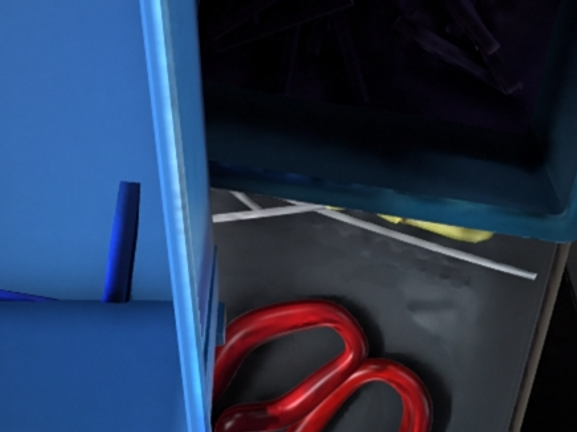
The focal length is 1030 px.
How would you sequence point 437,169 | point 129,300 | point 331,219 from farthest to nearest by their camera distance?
point 331,219
point 437,169
point 129,300

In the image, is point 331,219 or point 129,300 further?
point 331,219

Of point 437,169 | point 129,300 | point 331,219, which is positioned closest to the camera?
point 129,300

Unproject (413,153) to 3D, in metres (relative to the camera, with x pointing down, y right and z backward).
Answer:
(-0.022, 0.044, -0.360)

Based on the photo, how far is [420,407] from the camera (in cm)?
46.6

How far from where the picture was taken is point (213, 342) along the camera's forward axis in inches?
9.46

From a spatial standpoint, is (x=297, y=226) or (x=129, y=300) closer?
(x=129, y=300)

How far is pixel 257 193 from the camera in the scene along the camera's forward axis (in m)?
0.334

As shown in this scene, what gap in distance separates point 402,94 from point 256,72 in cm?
5.0

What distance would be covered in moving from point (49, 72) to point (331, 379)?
0.828ft

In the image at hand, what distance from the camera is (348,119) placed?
14.96 inches

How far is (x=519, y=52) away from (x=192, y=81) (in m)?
0.155

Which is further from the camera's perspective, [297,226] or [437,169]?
[297,226]

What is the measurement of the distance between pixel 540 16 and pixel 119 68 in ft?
0.516

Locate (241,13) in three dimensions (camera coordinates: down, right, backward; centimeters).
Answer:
(-6.4, -1.5, -32.4)

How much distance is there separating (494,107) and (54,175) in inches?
6.18

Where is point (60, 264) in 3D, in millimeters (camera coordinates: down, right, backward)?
(13, -59, -274)

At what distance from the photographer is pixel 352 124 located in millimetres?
376

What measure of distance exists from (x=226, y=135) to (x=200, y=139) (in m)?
0.113

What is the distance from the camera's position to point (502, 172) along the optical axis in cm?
35.6

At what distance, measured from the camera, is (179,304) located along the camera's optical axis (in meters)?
0.196

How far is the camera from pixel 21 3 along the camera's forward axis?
23.9 cm

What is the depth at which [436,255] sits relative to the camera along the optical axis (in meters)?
0.447
